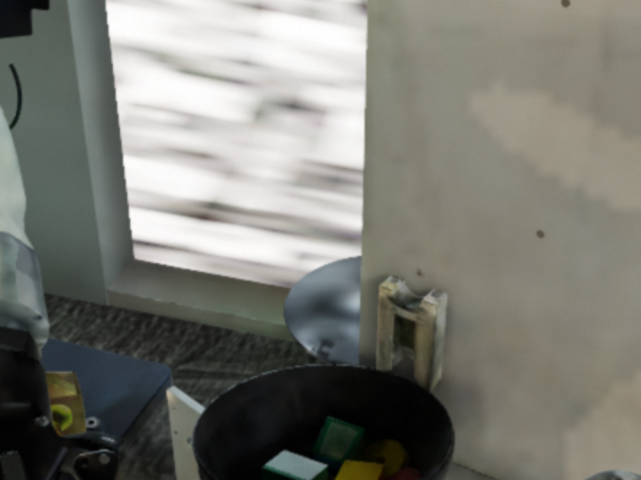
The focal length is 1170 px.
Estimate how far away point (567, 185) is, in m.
0.706
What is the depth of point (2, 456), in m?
0.600
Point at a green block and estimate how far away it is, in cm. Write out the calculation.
Location: (342, 447)
Endpoints: (319, 431), (360, 456)
Span in pixels = √((360 − 319)² + (456 − 431)²) = 48 px
Real span ≈ 3.4 cm
Distance from the camera = focal length × real span ÷ span in pixels = 1170 × 3.4 ÷ 48 = 82.9 cm
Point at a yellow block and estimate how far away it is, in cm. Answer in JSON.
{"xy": [352, 479], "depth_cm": 79.5}
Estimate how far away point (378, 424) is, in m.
0.847
